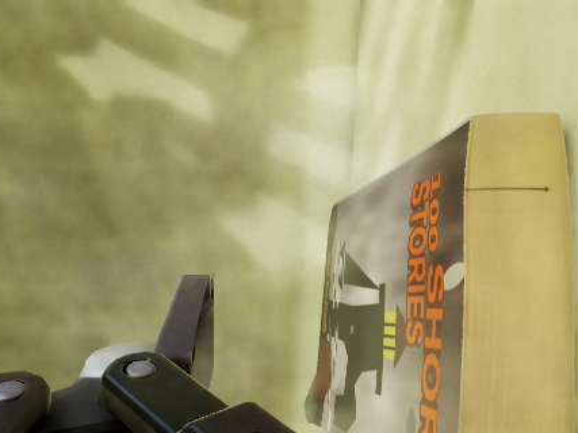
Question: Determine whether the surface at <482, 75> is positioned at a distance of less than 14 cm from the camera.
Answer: nope

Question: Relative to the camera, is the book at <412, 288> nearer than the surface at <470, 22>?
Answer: yep

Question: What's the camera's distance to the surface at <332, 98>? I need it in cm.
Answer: The camera is 41.7 cm from the surface at <332, 98>.

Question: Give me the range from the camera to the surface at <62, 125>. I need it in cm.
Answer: The surface at <62, 125> sits about 39.0 cm away.

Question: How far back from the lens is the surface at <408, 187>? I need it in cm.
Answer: Close to 23.9 cm.

